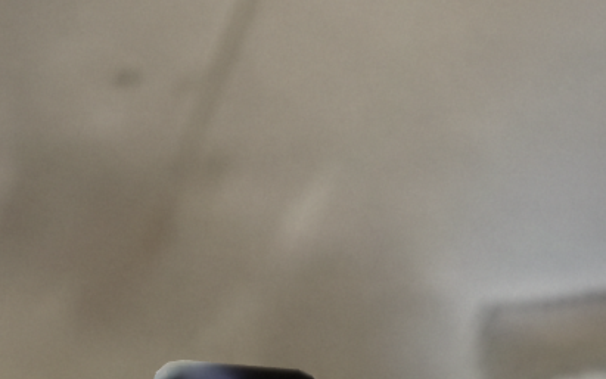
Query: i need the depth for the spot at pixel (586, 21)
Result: 6.8 in
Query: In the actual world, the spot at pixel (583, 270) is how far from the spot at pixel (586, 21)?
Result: 1.8 in
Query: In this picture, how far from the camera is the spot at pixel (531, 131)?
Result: 6.9 in
